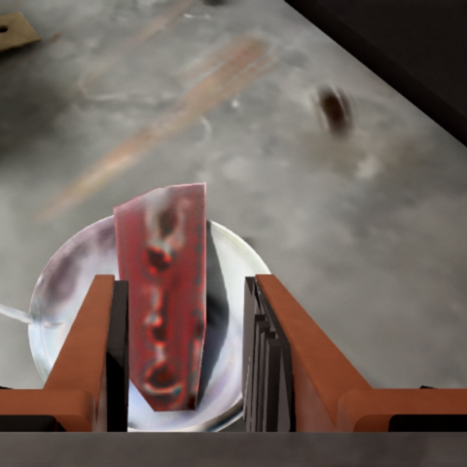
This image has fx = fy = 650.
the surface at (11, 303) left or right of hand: left
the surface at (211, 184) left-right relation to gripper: right
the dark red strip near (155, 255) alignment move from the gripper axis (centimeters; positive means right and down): [-0.4, 1.0]
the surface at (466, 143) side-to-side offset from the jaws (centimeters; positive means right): 14.6
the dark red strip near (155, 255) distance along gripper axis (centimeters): 9.2
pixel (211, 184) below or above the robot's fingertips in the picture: above
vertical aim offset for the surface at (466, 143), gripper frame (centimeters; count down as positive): -1.9
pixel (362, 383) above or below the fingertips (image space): below
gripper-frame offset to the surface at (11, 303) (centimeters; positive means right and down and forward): [-6.3, 3.9, 11.9]
